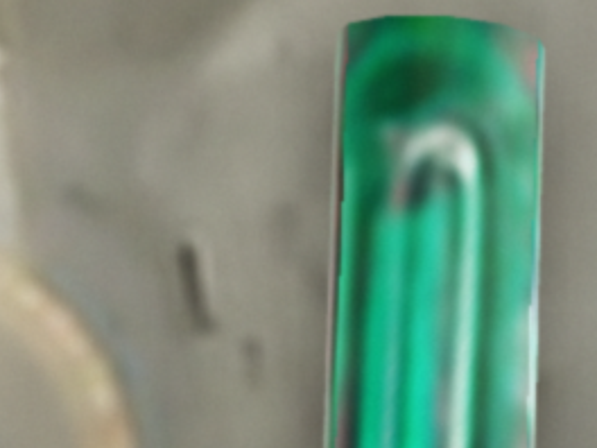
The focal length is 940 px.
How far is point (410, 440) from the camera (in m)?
0.099
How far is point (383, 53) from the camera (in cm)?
10.0
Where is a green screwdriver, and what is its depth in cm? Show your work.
Pixel: (462, 265)
Edges: (328, 328), (537, 334)
Span in the image = sqrt((537 - 328)^2 + (334 - 328)^2) = 209 px
Physical span ≈ 2.4 cm
Depth = focal length * physical span / span in the image = 940 * 2.4 / 209 = 10.8 cm
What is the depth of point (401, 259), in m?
0.099
